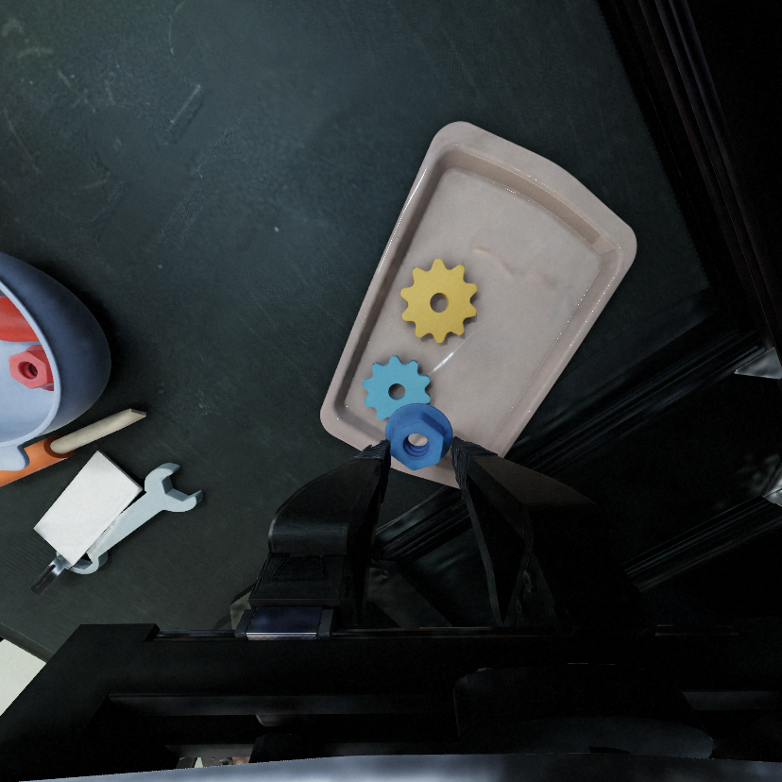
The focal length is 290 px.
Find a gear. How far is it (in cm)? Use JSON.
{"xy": [389, 376], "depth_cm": 21.3}
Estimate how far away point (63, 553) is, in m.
0.259
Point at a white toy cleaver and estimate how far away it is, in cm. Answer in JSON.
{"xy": [76, 526], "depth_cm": 25.3}
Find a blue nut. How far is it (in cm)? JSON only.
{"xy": [415, 458], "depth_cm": 13.7}
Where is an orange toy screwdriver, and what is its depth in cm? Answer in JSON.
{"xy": [42, 455], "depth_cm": 22.1}
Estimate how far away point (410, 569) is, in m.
0.291
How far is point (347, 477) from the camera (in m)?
0.097
